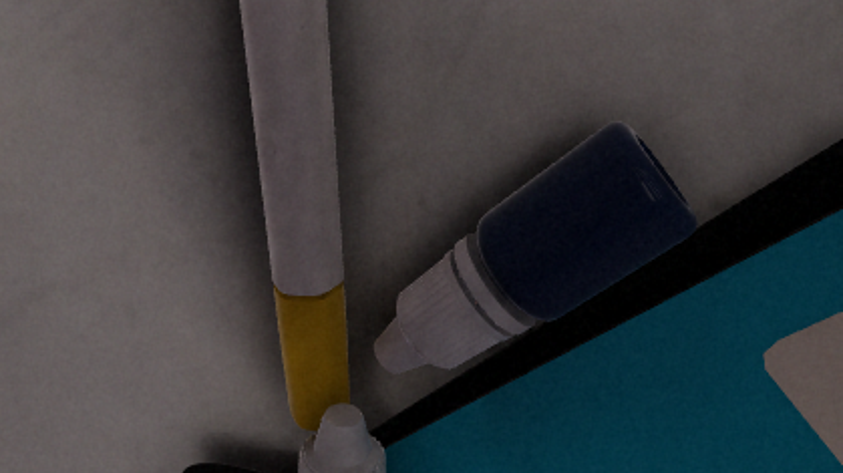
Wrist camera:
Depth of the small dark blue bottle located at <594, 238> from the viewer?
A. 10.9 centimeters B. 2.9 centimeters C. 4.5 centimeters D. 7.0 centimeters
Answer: A
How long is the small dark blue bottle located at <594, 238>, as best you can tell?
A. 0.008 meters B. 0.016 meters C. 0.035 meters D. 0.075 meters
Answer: C
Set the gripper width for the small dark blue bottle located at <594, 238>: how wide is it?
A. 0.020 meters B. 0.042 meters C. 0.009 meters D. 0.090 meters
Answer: A
